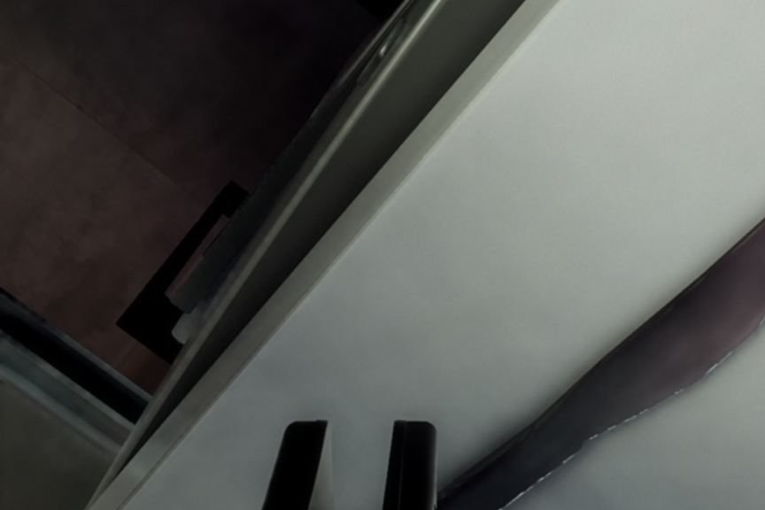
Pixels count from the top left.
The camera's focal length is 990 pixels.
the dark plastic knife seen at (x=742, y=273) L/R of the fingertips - right
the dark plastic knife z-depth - 188mm
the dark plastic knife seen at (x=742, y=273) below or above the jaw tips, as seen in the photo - above
